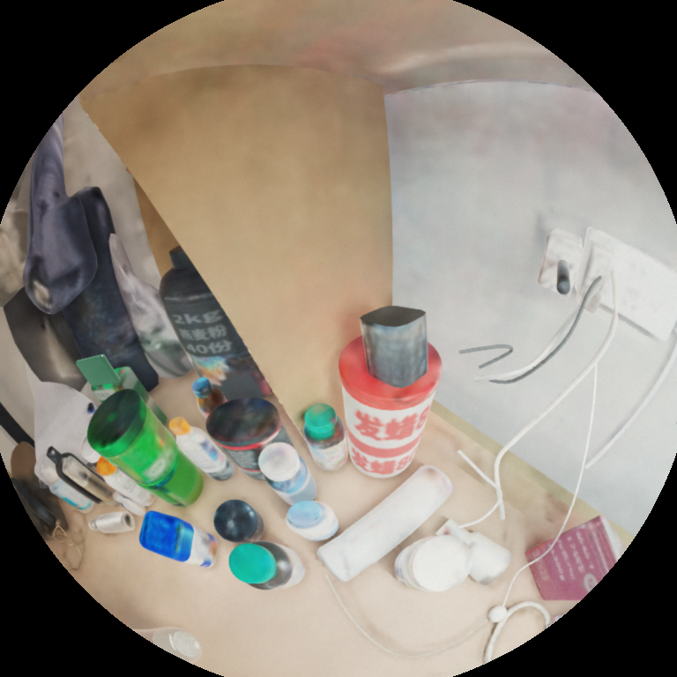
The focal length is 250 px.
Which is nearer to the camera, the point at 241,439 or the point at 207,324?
the point at 241,439

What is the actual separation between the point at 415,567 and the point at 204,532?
245mm

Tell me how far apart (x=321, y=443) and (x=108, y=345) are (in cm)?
44.1

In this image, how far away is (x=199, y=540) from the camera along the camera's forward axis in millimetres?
185

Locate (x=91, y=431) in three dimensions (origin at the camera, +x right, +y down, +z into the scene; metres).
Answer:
(-0.284, 0.107, 0.165)

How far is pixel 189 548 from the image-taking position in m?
0.162

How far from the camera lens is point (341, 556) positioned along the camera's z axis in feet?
0.584

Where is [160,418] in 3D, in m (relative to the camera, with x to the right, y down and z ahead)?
(-0.342, 0.154, 0.371)

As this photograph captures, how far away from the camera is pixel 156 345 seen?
15.79 inches

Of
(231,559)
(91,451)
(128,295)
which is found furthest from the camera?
(128,295)

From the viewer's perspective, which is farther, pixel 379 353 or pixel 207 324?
pixel 207 324

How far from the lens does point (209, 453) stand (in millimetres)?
261

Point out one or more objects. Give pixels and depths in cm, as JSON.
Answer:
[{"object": "white cylinder", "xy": [368, 545], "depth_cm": 18.6}, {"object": "pill bottle", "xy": [282, 468], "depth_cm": 21.6}, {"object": "green container", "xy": [187, 491], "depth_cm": 25.1}]

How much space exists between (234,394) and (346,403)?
25.7 cm

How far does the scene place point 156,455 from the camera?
0.206 m

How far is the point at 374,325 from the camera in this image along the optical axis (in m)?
0.178

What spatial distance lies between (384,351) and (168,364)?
47.5 cm

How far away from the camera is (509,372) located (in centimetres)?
14.3
